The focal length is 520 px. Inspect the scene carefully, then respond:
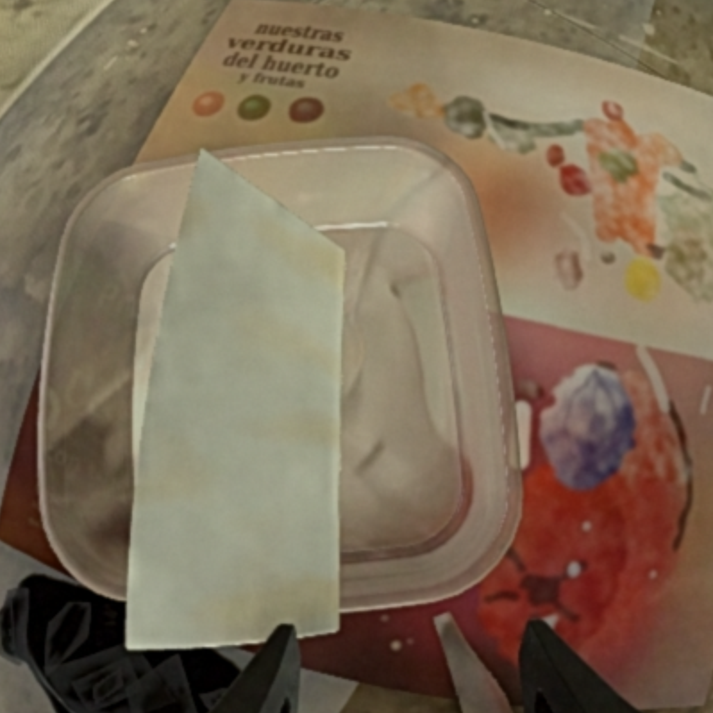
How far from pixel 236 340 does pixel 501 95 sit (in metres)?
0.169

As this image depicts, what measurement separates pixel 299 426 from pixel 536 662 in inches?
3.07

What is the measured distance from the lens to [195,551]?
124 mm

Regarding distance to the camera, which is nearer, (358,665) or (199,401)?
(199,401)

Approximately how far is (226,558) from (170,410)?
0.041m

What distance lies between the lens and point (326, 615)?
0.389 feet

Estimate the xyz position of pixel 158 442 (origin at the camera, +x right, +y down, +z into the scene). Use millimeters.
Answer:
(-52, 24, 131)

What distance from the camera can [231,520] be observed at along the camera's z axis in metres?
0.125

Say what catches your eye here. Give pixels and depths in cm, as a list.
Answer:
- flat pale slab (224,433): 13.1 cm

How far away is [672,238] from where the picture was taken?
190 millimetres

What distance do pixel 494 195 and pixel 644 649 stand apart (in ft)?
0.624

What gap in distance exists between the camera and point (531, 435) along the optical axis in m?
0.177

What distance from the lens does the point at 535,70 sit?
21.5 cm

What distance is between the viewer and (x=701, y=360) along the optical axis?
0.176 meters

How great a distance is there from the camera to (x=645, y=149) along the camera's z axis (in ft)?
0.660

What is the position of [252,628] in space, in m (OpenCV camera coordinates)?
(-0.026, 0.069, 0.118)

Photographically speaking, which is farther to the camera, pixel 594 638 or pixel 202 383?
pixel 594 638

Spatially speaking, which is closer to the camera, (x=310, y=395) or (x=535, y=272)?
(x=310, y=395)
